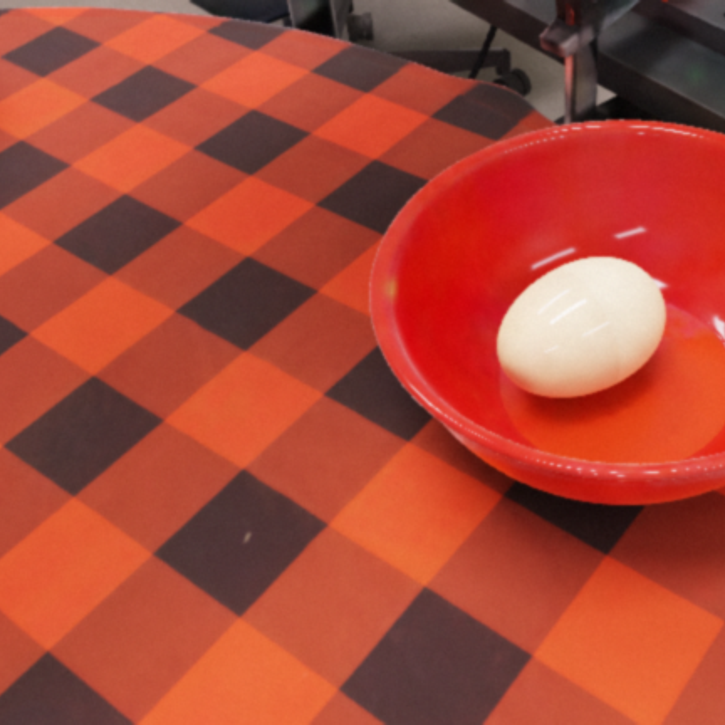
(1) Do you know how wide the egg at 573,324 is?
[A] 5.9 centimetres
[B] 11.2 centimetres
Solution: A
